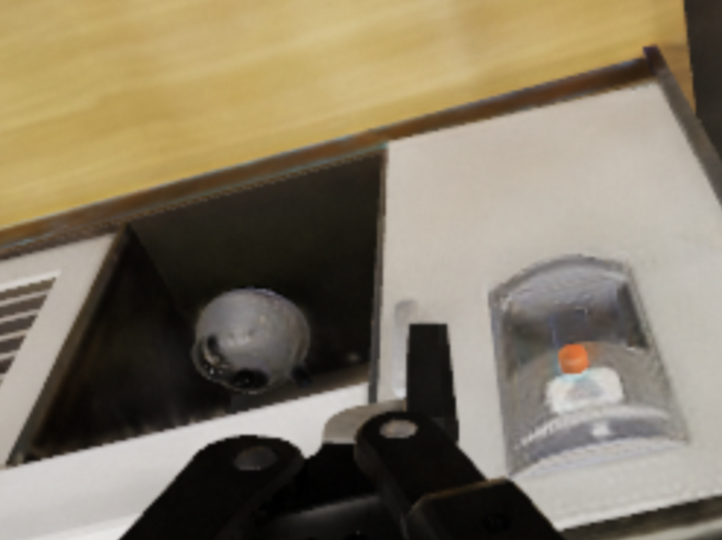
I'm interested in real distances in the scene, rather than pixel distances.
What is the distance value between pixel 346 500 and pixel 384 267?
0.641 meters

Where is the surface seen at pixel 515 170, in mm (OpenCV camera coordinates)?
(143, -91, 817)

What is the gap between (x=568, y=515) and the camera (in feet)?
1.644

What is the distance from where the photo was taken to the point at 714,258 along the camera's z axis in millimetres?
638

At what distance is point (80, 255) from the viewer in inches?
39.18

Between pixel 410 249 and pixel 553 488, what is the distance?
0.963ft

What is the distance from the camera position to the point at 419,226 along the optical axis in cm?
78.9

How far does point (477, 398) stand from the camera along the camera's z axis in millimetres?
598

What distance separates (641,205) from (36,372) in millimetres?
544

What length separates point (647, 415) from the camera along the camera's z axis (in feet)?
1.711

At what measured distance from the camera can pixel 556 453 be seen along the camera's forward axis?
532mm

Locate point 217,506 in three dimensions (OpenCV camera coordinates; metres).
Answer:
(-0.016, 0.027, 0.104)

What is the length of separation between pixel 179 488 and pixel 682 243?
0.616 meters

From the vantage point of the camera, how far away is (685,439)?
51.2 cm

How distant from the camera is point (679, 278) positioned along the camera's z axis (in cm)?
63.2

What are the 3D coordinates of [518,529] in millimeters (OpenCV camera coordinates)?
(16, 26, 89)

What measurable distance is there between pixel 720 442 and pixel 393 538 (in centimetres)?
44.6
